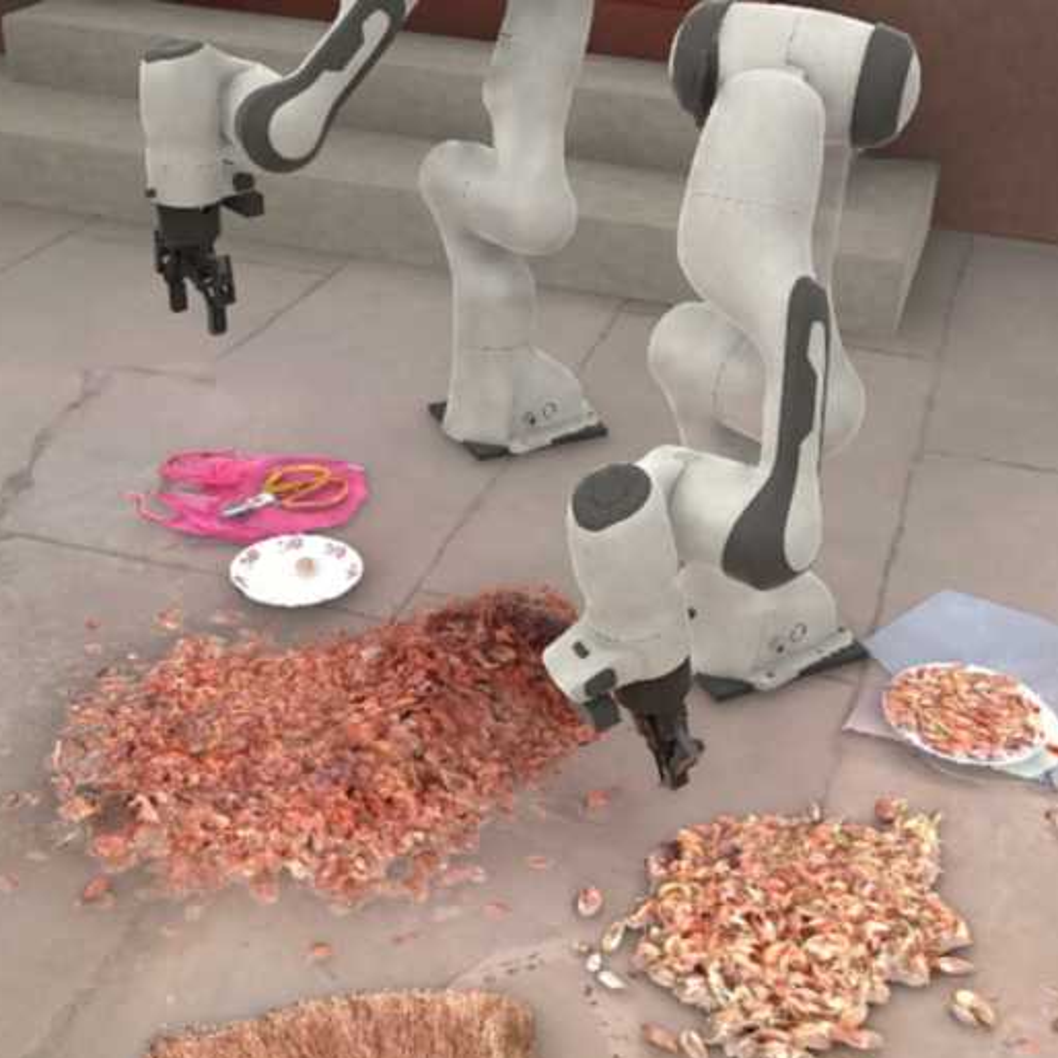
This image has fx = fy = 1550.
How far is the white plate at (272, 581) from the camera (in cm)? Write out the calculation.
True span ≈ 15.4 cm
Edges: (231, 570), (362, 570)
Span in pixels = 362 − 231 = 131 px
Depth = focal length × true span / span in pixels = 1550 × 15.4 / 131 = 182.2 cm
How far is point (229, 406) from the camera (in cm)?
224.6
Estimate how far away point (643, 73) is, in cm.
293.1
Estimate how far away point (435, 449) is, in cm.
216.1
